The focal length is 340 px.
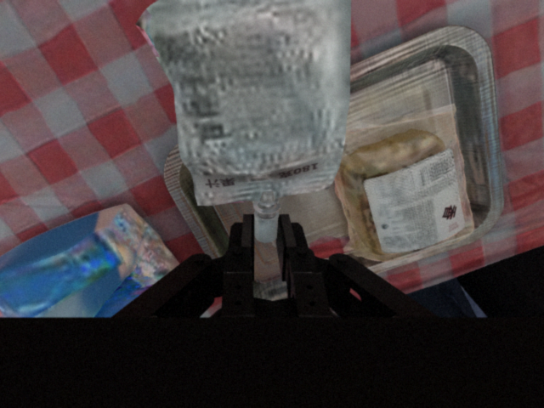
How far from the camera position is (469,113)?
0.271m

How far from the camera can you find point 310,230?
1.051 feet

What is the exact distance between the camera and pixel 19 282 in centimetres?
25.5

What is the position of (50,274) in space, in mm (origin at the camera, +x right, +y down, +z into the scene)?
(-173, 55, 254)

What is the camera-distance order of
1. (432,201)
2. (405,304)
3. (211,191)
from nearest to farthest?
(405,304) → (211,191) → (432,201)

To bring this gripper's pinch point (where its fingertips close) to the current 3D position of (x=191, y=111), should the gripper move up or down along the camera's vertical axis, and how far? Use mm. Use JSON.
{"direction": "up", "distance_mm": 62}

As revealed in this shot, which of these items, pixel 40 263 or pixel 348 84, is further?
pixel 40 263

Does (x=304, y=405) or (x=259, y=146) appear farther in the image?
(x=259, y=146)

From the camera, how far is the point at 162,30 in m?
0.141

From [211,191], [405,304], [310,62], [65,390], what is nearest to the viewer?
[65,390]

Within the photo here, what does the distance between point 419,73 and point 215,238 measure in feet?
0.692

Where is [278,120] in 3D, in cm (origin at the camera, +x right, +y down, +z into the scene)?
(0.3, -4.0, 16.3)

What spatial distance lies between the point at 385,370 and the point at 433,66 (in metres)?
0.279

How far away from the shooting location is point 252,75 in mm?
158

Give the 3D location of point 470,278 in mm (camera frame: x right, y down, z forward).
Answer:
(329, 124, 589)

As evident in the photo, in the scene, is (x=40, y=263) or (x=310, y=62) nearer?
(x=310, y=62)

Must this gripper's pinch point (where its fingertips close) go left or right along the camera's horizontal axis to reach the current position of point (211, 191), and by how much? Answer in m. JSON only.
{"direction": "left", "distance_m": 0.030}

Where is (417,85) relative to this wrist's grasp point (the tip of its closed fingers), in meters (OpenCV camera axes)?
(0.115, -0.108, 0.066)

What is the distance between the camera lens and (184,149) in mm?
164

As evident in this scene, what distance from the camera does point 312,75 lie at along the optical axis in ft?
0.524

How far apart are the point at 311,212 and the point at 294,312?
185 mm

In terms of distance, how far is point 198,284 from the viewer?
0.509ft

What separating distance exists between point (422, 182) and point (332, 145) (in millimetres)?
97

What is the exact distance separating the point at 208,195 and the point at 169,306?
0.069 metres

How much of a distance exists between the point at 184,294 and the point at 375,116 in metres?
0.209

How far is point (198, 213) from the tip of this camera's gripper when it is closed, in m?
0.105

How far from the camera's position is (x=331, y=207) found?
31.1cm
